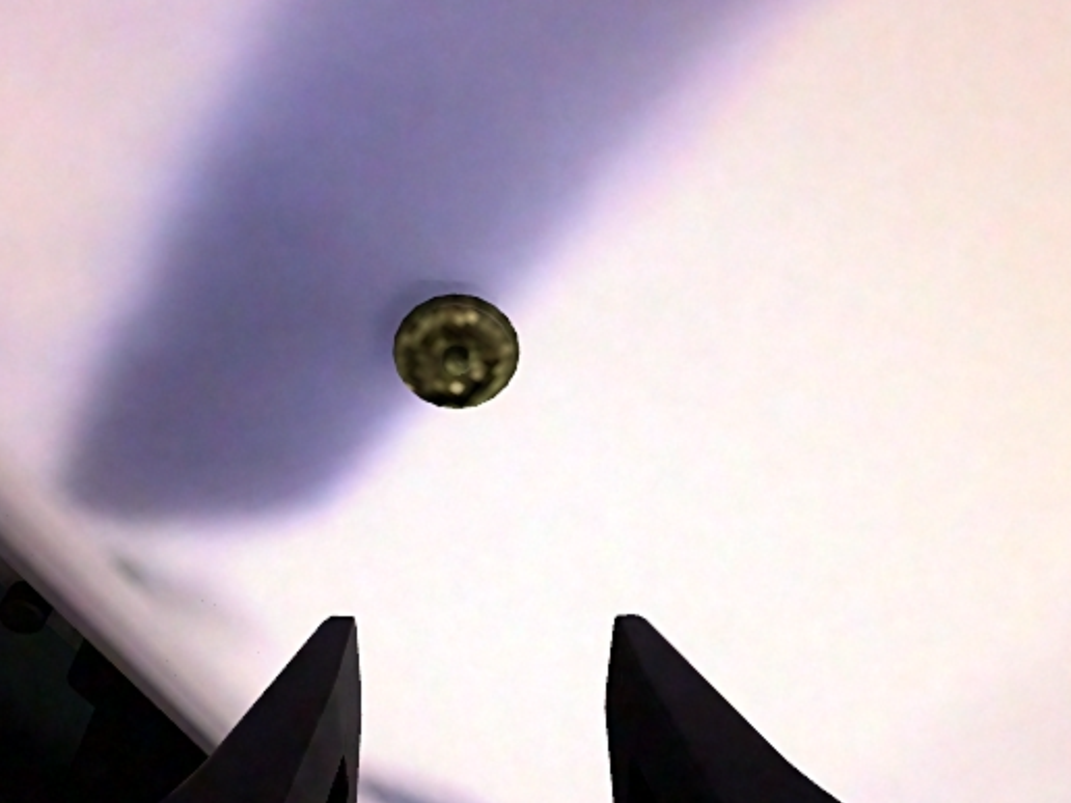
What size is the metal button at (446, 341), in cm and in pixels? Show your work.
Actual span ≈ 1.9 cm
Endpoints: (413, 308), (499, 394)
Span in pixels = √((499 − 413)² + (394 − 308)²) = 122 px
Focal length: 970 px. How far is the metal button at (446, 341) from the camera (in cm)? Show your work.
Distance = focal length × actual span / span in pixels = 970 × 1.9 / 122 = 15.1 cm
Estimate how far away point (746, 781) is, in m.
0.069
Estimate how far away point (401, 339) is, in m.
0.143
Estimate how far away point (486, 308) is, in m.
0.140
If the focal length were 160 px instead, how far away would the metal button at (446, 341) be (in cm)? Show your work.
Distance = focal length × actual span / span in pixels = 160 × 1.9 / 122 = 2.5 cm
